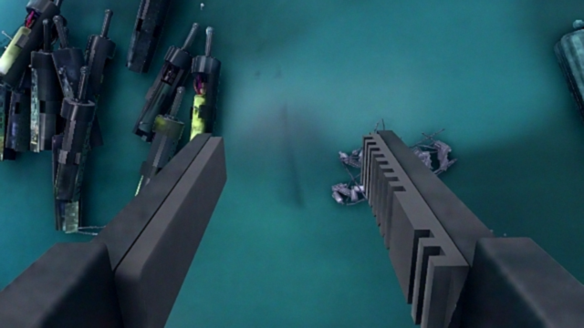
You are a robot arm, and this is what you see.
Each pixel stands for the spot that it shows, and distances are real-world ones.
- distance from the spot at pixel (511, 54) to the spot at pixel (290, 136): 0.198 metres
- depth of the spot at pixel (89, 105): 0.357 metres
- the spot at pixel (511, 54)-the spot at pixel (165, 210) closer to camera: The spot at pixel (165, 210)
